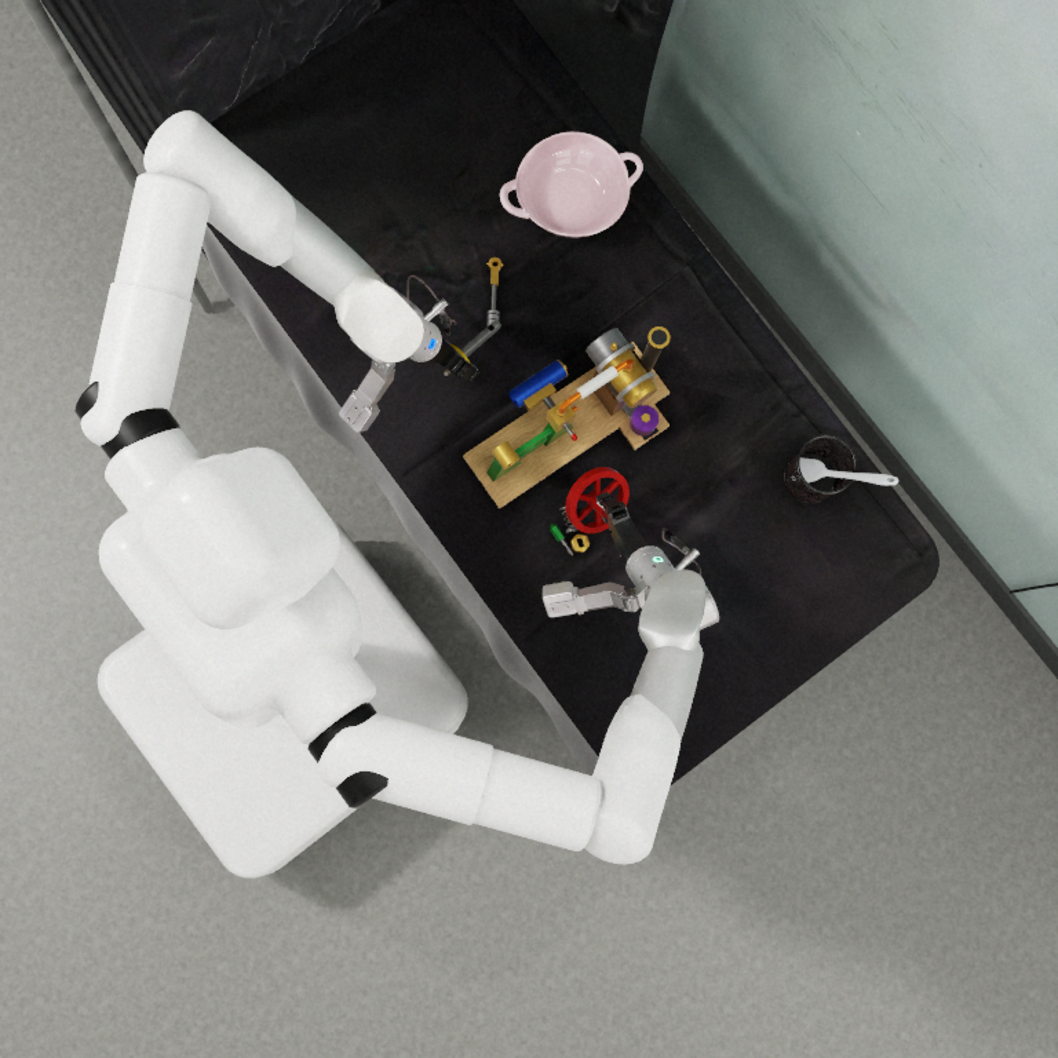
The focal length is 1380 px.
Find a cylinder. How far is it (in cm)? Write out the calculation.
Location: (542, 390)
Edge pixels: (518, 407), (567, 375)
Size in pixels = √((567 - 518)² + (407 - 375)²) = 59 px
Actual size ≈ 8.6 cm
Depth = focal length × actual size / size in pixels = 1380 × 8.6 / 59 = 201.2 cm
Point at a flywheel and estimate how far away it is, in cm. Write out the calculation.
Location: (595, 506)
Edge pixels: (573, 526), (619, 472)
Size in pixels = √((619 - 573)² + (526 - 472)²) = 71 px
Actual size ≈ 10.1 cm
Depth = focal length × actual size / size in pixels = 1380 × 10.1 / 71 = 196.3 cm
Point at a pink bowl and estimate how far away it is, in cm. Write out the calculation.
Location: (580, 200)
Edge pixels: (522, 160), (625, 208)
Size in pixels = √((625 - 522)² + (208 - 160)²) = 114 px
Actual size ≈ 17.1 cm
Depth = focal length × actual size / size in pixels = 1380 × 17.1 / 114 = 207.0 cm
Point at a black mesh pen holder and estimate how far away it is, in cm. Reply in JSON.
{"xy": [830, 482], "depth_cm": 206.4}
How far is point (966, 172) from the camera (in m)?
1.948
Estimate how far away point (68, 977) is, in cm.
261.6
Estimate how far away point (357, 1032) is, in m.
2.625
